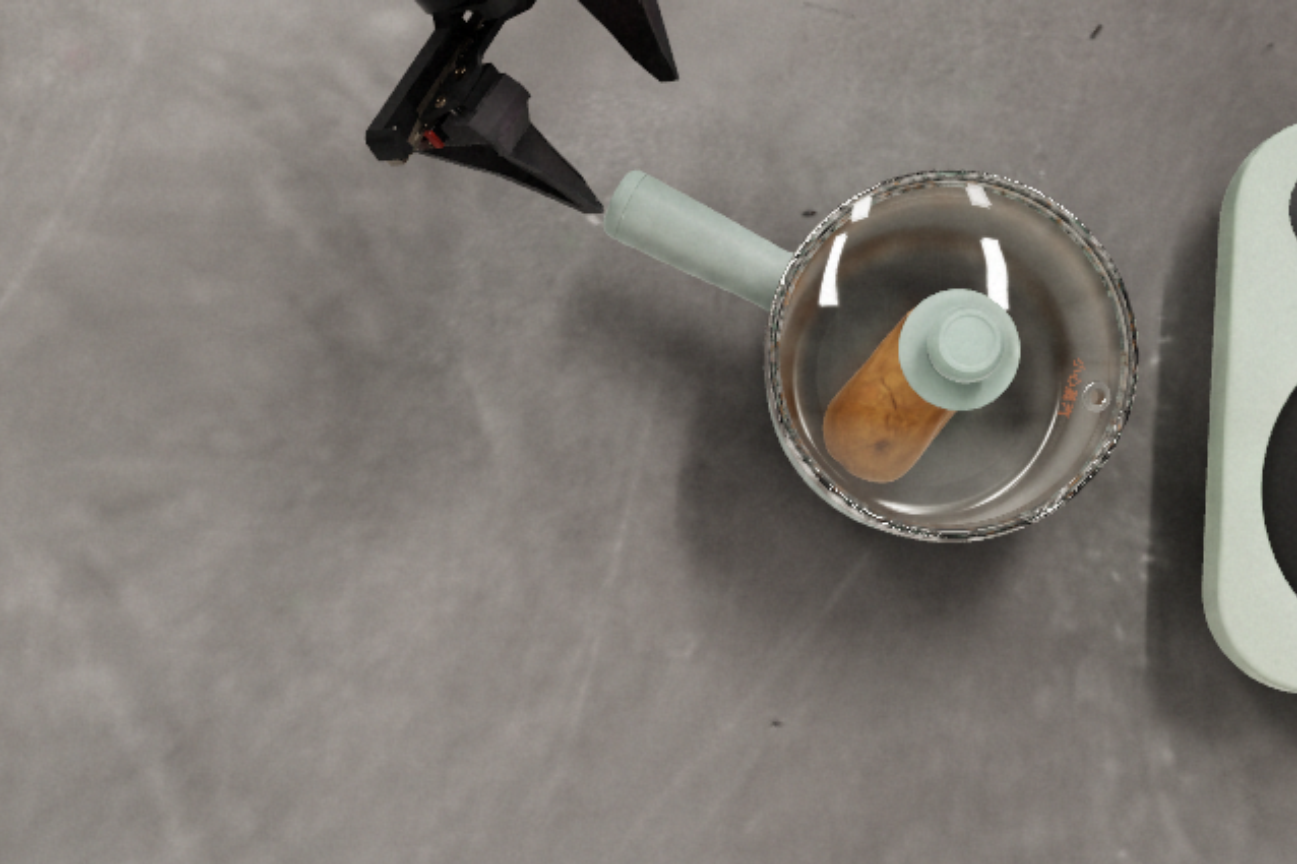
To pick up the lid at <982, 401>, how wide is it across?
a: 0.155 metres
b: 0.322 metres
a
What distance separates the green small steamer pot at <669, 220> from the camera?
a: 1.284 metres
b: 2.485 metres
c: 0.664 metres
c
